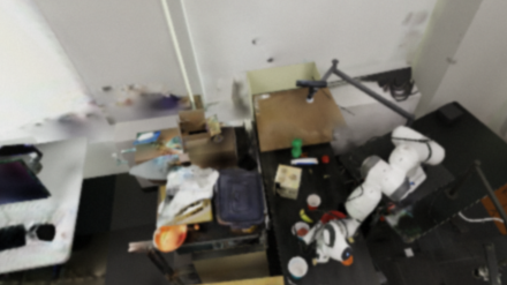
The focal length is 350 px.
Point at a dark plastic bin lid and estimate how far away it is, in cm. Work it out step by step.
Pixel: (233, 194)
Endpoints: (215, 200), (262, 196)
Span in the image = sqrt((262 - 215)^2 + (200 - 196)^2) = 47 px
True span: about 27.2 cm
Depth = focal length * true span / span in the image = 350 * 27.2 / 47 = 202.6 cm
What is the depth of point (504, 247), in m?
2.635
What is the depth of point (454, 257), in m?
2.597
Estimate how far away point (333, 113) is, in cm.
230.6
